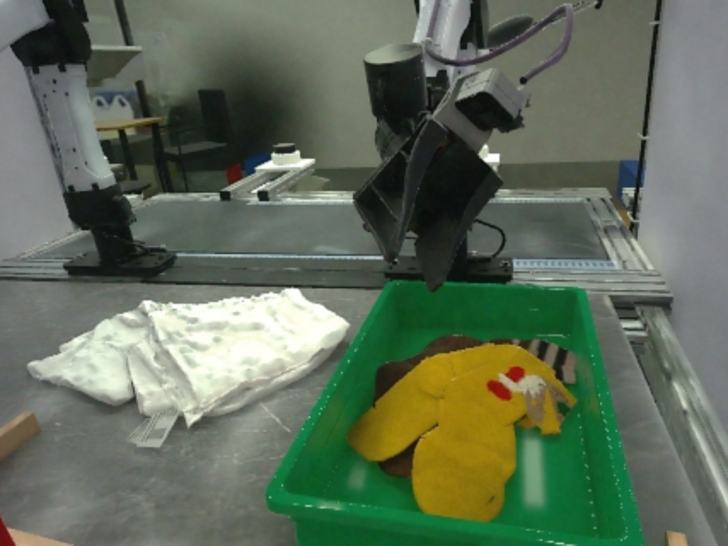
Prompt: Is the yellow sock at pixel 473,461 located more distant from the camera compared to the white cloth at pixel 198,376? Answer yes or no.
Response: No

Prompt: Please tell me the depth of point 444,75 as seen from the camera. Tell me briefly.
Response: The camera's distance to point 444,75 comes out to 58.1 centimetres.

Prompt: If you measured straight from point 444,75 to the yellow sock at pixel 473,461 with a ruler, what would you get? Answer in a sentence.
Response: Between point 444,75 and the yellow sock at pixel 473,461, the distance is 41.0 centimetres.

